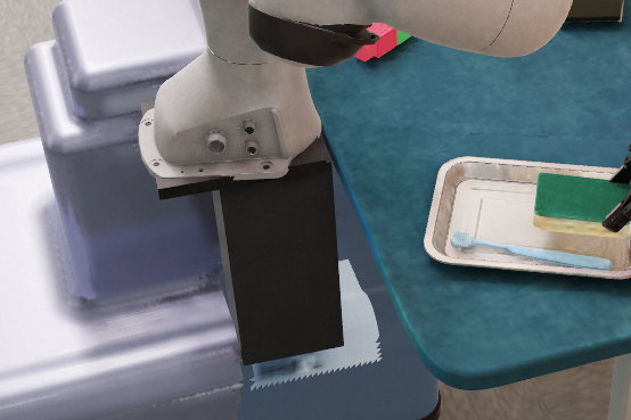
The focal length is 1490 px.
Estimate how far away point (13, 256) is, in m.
2.213
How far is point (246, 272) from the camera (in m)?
1.911
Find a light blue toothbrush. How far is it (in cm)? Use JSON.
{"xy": [597, 262], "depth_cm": 167.6}
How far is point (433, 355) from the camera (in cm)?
159.1
